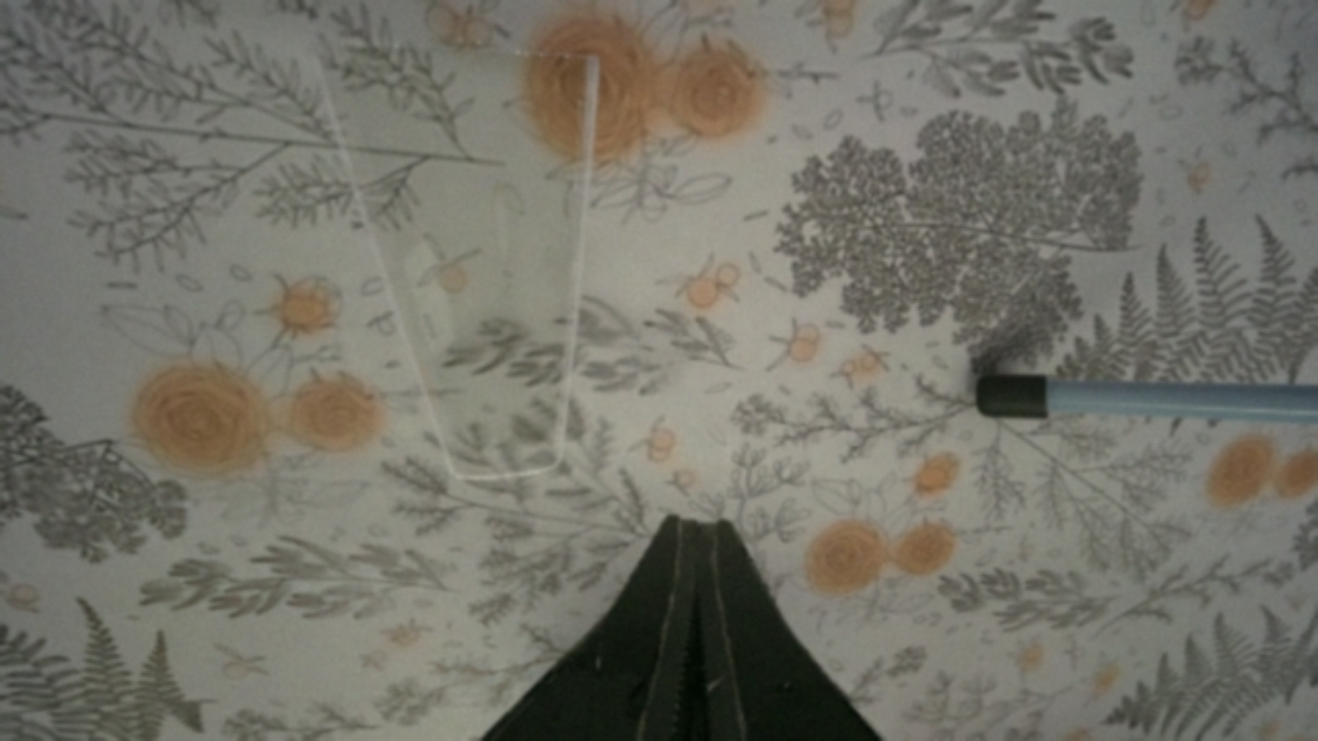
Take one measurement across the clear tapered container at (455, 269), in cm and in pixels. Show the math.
True size ≈ 13.7 cm
Endpoints: (455, 39), (455, 475)
Size in pixels = 475 - 39 = 436 px
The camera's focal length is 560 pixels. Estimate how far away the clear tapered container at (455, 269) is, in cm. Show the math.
Distance from the camera = focal length * true size / size in pixels = 560 * 13.7 / 436 = 17.6 cm
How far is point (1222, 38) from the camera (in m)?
0.216
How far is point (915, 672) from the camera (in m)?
0.285
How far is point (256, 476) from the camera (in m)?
0.199
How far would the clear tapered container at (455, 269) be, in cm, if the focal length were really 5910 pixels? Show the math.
Distance from the camera = focal length * true size / size in pixels = 5910 * 13.7 / 436 = 185.7 cm
